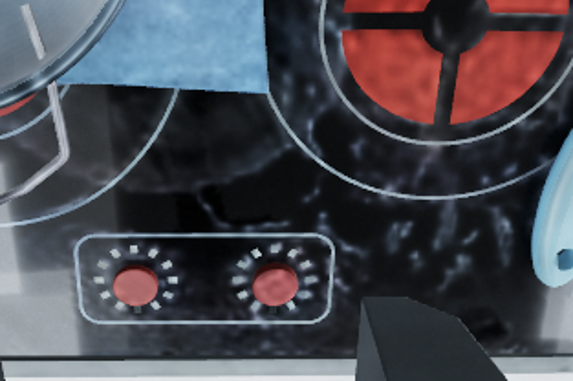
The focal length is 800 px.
> How far apart are the jaw tips and the spot at (44, 24)?
A. 46 millimetres B. 74 millimetres C. 121 millimetres D. 196 millimetres
B
